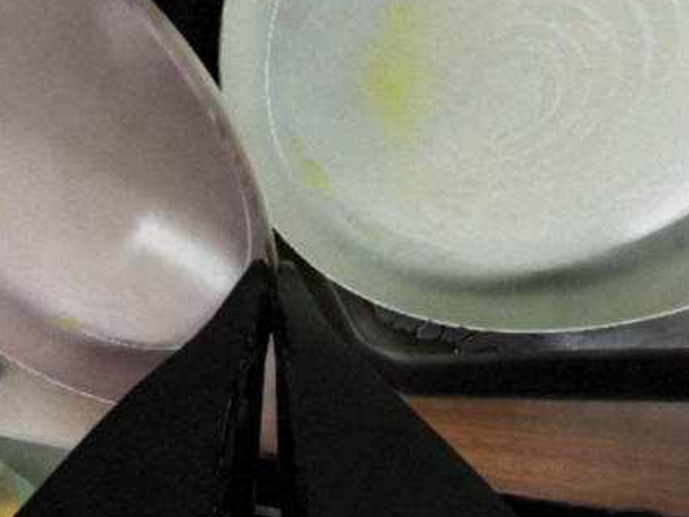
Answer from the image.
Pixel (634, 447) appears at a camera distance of 0.253 m.
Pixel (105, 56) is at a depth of 0.078 m.
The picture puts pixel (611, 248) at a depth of 0.162 m.
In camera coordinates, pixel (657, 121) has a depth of 0.129 m.
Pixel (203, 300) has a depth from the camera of 0.130 m.
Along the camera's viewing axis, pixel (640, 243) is 0.158 m out.
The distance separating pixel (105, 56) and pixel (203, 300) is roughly 0.084 m.
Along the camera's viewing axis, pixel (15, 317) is 0.157 m out.
